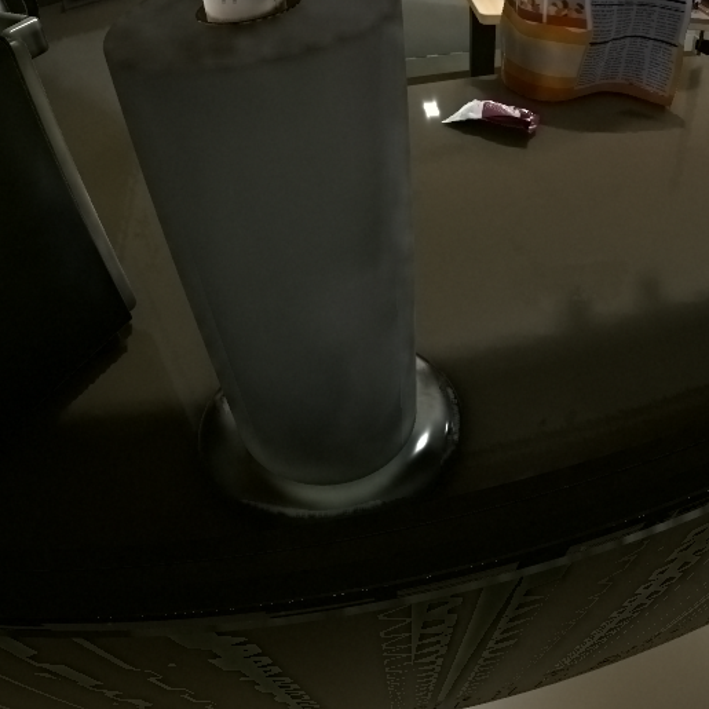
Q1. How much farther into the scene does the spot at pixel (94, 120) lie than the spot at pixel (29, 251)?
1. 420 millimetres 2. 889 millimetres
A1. 1

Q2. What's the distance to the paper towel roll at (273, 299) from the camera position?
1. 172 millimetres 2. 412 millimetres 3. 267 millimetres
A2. 3

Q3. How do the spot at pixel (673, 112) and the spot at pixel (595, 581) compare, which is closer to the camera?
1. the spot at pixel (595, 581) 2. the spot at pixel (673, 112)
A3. 1

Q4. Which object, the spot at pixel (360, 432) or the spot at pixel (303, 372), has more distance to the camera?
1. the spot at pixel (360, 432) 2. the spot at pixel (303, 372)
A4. 1

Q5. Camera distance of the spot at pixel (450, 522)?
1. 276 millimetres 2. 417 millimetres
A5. 1

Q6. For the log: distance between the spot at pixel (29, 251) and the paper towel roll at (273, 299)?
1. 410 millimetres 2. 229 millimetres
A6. 2

